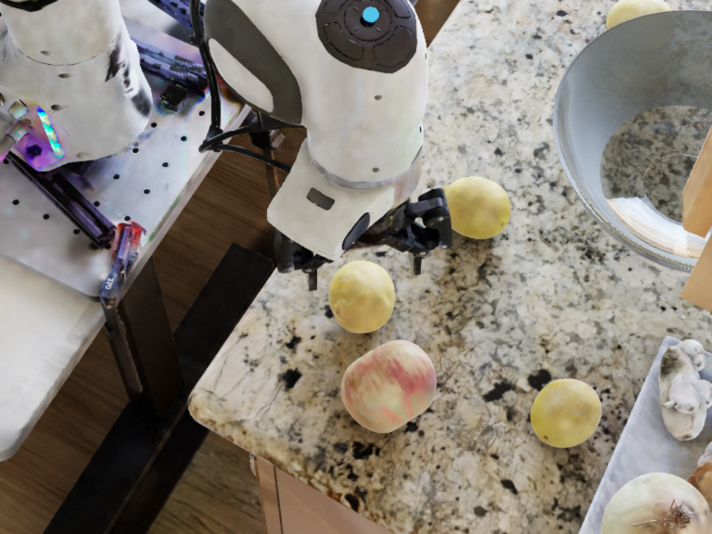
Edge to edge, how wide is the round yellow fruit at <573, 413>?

62 mm

